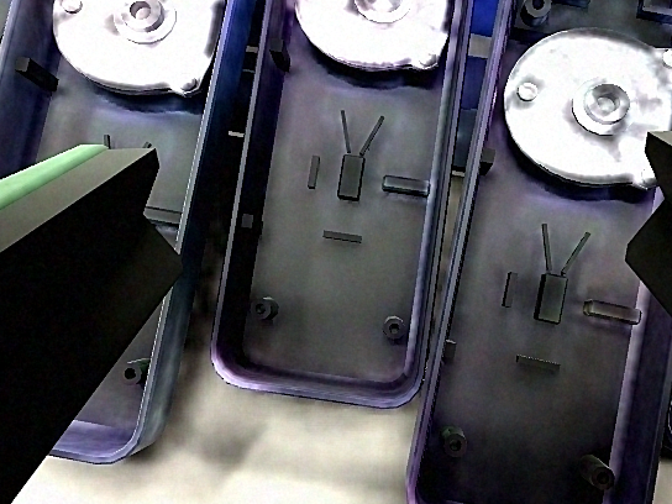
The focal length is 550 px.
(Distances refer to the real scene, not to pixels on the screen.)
The estimated distance from the point at column 419, row 327 to the point at column 389, row 51 is 85 mm.
The estimated distance from the point at column 242, row 201 to the point at column 500, row 192 is 76 mm.
The estimated distance from the point at column 320, row 383 to the point at column 510, row 117 is 96 mm.
The point at column 389, row 51 has a depth from the camera of 170 mm.
The depth of the point at column 320, row 383 is 167 mm.
